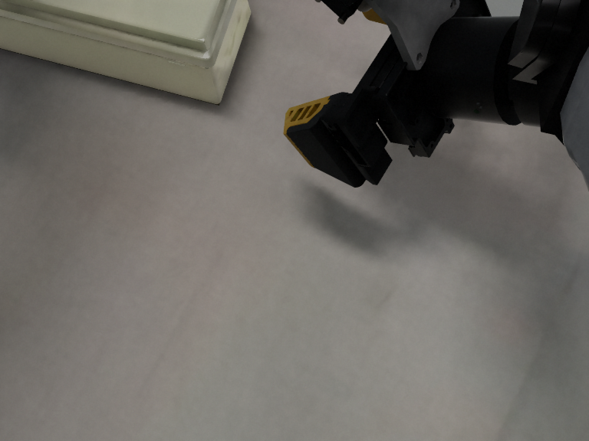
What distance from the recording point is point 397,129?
0.344m

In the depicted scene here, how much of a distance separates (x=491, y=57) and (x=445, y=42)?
3.1cm

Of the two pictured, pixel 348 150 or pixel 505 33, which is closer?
pixel 505 33

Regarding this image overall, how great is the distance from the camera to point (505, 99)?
32.1 cm

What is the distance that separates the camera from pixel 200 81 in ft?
1.574

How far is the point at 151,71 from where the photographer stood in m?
0.489

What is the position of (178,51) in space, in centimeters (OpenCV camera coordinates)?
(-8.5, -12.4, 44.7)

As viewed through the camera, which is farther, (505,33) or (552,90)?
(505,33)

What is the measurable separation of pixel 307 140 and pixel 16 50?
31.3cm

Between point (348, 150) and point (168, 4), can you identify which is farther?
point (168, 4)

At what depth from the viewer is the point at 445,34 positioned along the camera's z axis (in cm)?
33.1

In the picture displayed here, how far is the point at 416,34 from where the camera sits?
0.324 metres

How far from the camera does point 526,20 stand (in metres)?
0.236

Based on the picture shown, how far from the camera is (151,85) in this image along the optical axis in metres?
0.513

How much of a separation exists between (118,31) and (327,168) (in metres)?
0.198

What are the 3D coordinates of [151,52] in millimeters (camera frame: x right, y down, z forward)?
(-107, -126, 458)

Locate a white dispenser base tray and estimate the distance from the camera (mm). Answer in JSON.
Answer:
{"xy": [129, 60], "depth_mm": 482}

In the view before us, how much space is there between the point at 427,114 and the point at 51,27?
300 millimetres
